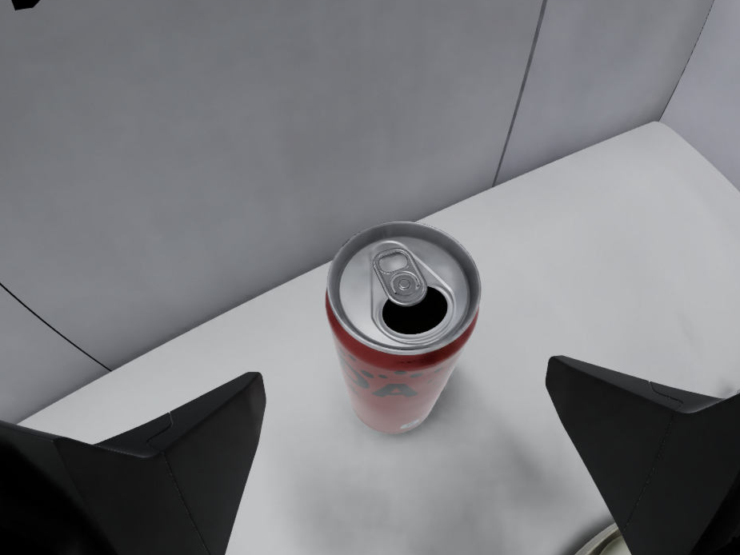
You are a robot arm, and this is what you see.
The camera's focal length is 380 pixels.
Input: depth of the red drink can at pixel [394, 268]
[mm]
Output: ~138 mm.
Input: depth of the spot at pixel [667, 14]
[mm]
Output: ~271 mm.
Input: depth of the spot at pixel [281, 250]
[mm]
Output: ~284 mm.
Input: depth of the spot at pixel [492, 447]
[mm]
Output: ~231 mm.
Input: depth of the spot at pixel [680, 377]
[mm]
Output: ~245 mm.
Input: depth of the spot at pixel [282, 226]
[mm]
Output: ~265 mm.
